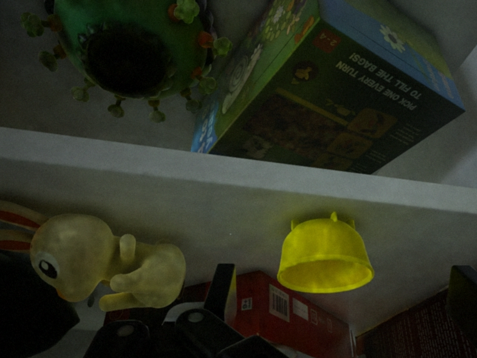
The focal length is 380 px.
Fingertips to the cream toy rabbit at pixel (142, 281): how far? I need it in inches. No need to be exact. Approximately 5 in.
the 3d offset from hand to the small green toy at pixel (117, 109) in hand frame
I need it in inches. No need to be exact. Left: 9 in; up: 2 in; forward: 13 in.
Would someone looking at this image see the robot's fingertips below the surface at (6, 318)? No.
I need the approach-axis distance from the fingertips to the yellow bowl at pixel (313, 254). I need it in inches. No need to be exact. Approximately 2 in.
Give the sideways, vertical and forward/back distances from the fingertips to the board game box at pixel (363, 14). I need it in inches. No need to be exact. Right: 2 in; up: 6 in; forward: 9 in.
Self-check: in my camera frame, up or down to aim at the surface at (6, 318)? Down.
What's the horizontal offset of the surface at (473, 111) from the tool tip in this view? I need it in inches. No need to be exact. Right: 8 in.
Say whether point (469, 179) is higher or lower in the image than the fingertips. Higher.
